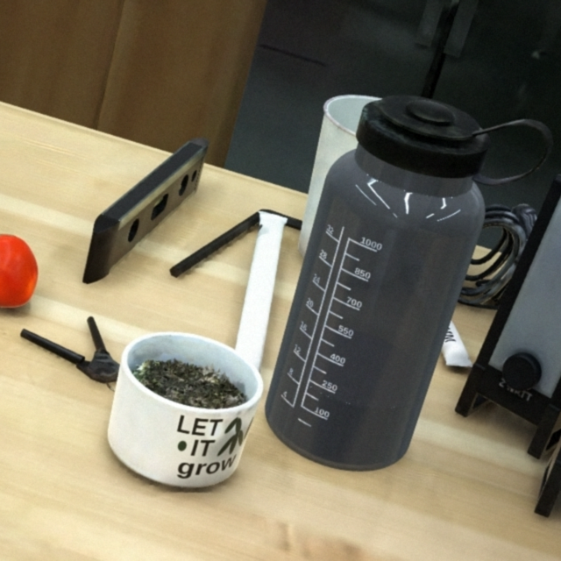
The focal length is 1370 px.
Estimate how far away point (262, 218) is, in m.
1.055
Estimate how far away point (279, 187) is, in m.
1.164
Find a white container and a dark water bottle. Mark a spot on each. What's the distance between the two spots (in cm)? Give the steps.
White container: pixel (191, 389), depth ~ 77.4 cm
Dark water bottle: pixel (425, 232), depth ~ 73.0 cm
Offset across the image ~ 15.1 cm
Depth offset = 77.4 - 73.0 = 4.4 cm
Distance = sqrt(offset across the image**2 + depth offset**2) = sqrt(15.1**2 + 4.4**2) = 15.7 cm
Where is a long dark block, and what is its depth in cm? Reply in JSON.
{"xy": [168, 189], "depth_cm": 103.4}
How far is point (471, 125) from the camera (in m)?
0.745
